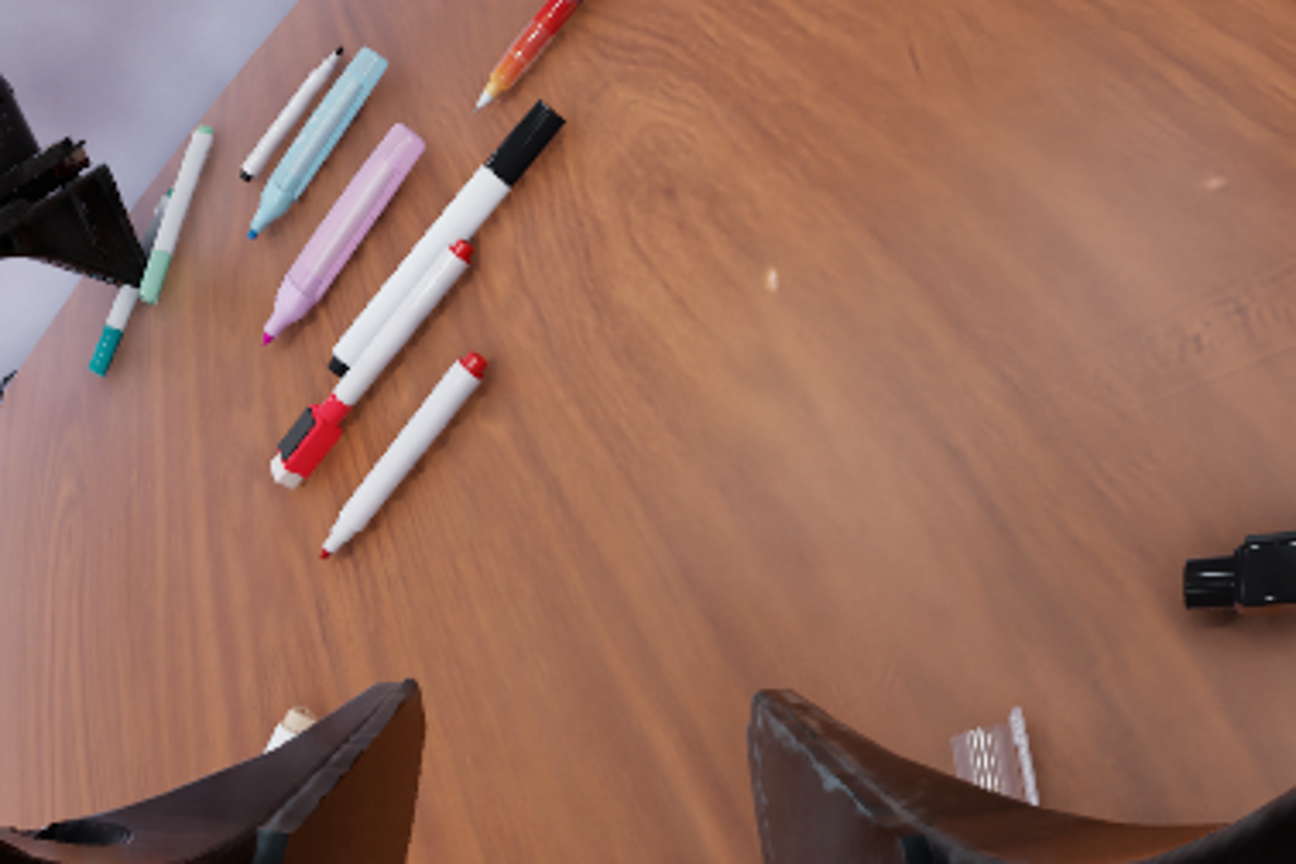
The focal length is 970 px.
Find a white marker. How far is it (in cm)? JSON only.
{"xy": [420, 262], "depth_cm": 33.7}
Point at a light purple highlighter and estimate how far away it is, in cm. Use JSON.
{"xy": [303, 282], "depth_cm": 38.5}
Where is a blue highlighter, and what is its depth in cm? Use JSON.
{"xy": [300, 156], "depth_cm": 44.3}
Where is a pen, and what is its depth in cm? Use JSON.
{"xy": [543, 22], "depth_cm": 35.6}
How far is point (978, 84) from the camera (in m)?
0.225
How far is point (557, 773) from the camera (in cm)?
22.1
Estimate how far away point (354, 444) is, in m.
0.336
